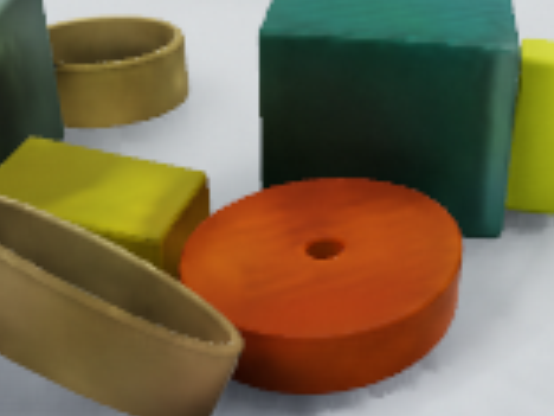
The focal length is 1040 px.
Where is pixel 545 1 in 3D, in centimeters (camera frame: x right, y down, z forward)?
(5.6, -4.3, 21.1)

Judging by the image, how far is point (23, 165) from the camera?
14.8 centimetres

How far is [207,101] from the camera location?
19.5 centimetres

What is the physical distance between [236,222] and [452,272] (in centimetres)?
3.1

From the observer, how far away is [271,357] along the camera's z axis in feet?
0.414

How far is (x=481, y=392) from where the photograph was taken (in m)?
0.115

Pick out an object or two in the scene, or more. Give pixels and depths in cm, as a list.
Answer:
- orange-red disc [271, 264]: 13.6 cm

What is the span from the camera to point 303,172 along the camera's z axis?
0.156 metres

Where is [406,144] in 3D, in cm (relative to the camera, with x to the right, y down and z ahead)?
(1.9, -0.9, 15.0)

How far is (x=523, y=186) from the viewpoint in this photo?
0.157m

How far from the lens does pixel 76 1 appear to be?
229mm

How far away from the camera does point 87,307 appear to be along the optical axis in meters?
0.120
